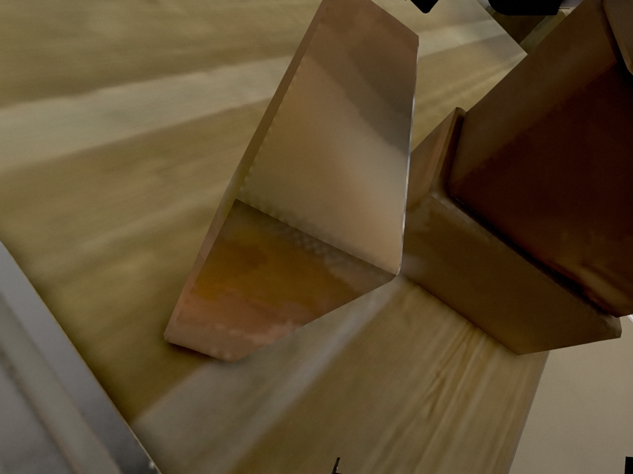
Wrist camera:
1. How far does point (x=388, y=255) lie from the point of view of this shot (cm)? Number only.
7.5
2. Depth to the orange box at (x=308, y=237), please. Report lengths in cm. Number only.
6.8
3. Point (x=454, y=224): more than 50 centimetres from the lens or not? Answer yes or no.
No
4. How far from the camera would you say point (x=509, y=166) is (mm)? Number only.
187
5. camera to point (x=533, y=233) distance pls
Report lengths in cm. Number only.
21.2
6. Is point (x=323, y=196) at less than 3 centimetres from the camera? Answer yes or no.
No
